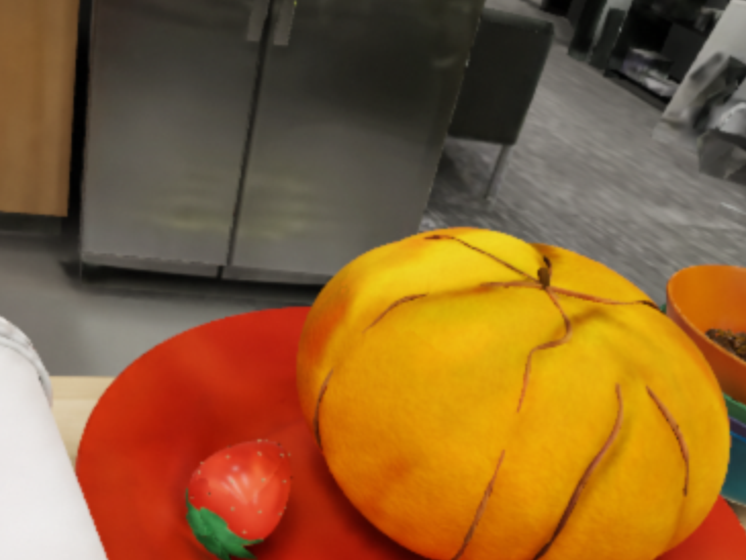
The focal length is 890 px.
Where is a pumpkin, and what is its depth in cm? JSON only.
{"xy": [587, 401], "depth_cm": 26.4}
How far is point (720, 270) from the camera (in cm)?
43.8
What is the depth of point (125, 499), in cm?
30.8
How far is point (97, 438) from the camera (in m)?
0.327
